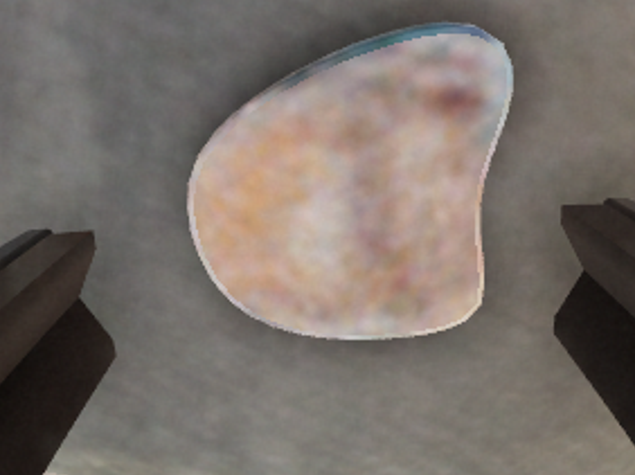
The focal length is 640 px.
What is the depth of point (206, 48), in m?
0.101
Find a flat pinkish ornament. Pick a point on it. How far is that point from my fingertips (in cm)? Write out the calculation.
Where the fingertips would meet: at (329, 260), depth ~ 10.8 cm
Flat pinkish ornament: at (381, 169), depth ~ 10.8 cm
Forward = object depth - fingertip depth = 10.8 - 10.8 = 0.0 cm
Right of the fingertips ~ 0.9 cm
Down from the fingertips ~ -1.5 cm
Total distance = sqrt(forward**2 + right**2 + down**2) = sqrt(0.0**2 + 0.9**2 + (-1.5)**2) = 1.7 cm
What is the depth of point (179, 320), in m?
0.125
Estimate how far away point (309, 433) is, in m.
0.140
